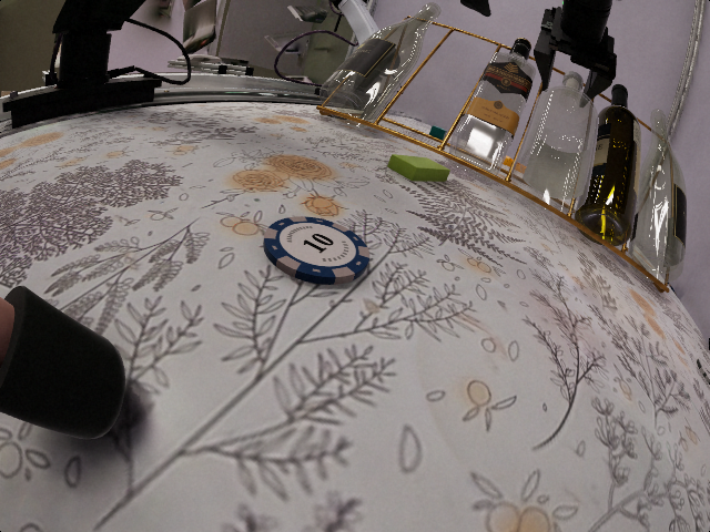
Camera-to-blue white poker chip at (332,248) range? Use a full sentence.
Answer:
The depth at the blue white poker chip at (332,248) is 10.8 cm.
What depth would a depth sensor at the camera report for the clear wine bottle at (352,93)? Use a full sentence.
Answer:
In this image, the depth of the clear wine bottle at (352,93) is roughly 30.9 cm.
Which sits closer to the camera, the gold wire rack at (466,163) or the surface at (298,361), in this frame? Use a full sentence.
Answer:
Of the gold wire rack at (466,163) and the surface at (298,361), nearest the camera position is the surface at (298,361).
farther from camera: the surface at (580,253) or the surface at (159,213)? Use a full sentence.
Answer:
Of the two, the surface at (580,253) and the surface at (159,213), the farther is the surface at (580,253).
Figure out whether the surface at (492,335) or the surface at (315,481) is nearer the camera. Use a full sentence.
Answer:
For the surface at (315,481) versus the surface at (492,335), closer to the camera is the surface at (315,481).
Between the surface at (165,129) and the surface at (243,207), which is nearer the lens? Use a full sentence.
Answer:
The nearer to the camera, of the surface at (243,207) and the surface at (165,129), is the surface at (243,207).
